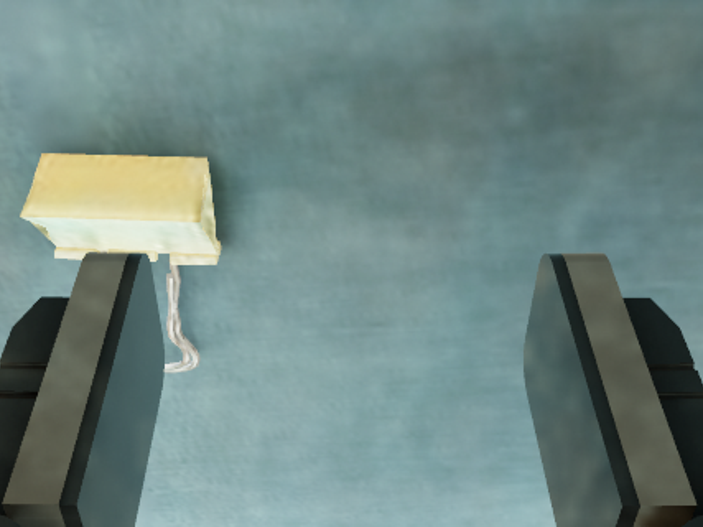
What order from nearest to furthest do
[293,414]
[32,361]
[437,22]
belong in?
1. [32,361]
2. [437,22]
3. [293,414]

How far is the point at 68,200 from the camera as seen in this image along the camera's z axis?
0.175 meters

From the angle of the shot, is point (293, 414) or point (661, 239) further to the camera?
point (293, 414)

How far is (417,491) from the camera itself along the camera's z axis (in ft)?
0.779

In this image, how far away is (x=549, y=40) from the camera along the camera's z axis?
0.154 metres

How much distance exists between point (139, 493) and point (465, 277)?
0.315 feet

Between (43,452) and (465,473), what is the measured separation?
157 millimetres

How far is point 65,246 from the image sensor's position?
0.615ft

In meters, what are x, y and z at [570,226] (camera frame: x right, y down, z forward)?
(0.041, -0.007, 0.178)

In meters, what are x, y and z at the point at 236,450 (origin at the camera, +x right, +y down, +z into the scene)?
(-0.029, 0.046, 0.235)

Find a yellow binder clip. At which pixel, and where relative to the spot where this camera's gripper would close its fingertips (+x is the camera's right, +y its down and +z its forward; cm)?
[60,205], offset (-5.3, -1.9, 5.9)

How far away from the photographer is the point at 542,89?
0.524 ft

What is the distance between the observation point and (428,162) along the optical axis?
17.2 centimetres

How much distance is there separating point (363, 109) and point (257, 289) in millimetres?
50

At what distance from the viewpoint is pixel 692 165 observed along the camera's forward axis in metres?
0.166

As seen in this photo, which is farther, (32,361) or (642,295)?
(642,295)

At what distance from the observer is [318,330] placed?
0.203 m

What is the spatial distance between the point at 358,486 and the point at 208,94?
0.115 m
